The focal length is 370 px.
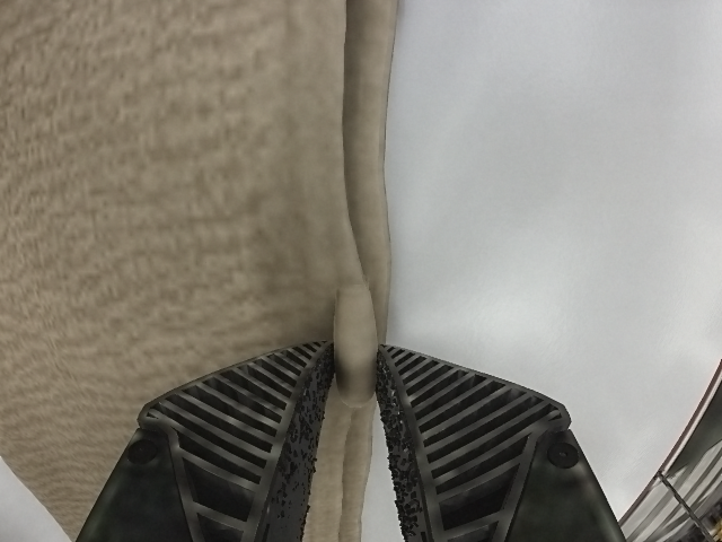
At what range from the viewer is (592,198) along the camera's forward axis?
9.8 centimetres

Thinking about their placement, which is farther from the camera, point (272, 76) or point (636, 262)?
point (636, 262)

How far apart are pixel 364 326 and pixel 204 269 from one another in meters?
0.04

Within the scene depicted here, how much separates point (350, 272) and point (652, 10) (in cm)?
13.3

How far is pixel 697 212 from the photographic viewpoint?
107 mm

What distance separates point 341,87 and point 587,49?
0.07m

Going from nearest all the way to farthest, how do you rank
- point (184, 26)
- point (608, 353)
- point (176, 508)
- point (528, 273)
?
1. point (176, 508)
2. point (184, 26)
3. point (528, 273)
4. point (608, 353)

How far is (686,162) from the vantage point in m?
0.10

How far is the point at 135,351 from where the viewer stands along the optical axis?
0.09 meters

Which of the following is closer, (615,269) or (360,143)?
(360,143)

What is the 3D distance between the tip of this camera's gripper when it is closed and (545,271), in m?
0.06

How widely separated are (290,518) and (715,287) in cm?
20.7

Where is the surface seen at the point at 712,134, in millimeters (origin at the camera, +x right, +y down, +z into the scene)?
(142, -55, 95)

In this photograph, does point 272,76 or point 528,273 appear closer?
point 272,76

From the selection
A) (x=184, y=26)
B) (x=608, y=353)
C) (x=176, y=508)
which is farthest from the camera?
(x=608, y=353)

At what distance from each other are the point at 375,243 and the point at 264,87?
0.04m

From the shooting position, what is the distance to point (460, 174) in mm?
91

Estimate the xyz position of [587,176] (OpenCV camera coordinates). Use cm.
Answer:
(6.8, -2.8, 9.5)

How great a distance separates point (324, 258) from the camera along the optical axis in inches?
3.28

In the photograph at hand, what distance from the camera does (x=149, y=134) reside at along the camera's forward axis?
66 mm

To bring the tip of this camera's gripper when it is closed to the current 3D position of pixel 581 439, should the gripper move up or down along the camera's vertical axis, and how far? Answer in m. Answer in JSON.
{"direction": "down", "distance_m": 0.065}

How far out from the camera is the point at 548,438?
48mm

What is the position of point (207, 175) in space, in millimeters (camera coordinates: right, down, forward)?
(-32, -20, 72)

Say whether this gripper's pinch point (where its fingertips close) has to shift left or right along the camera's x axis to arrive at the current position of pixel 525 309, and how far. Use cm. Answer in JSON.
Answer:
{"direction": "right", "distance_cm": 5.4}

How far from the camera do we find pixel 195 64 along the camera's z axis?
62mm

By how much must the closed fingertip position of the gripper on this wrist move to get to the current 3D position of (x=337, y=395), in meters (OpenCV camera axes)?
(-0.005, 0.016, 0.005)

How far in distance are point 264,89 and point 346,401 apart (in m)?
0.07
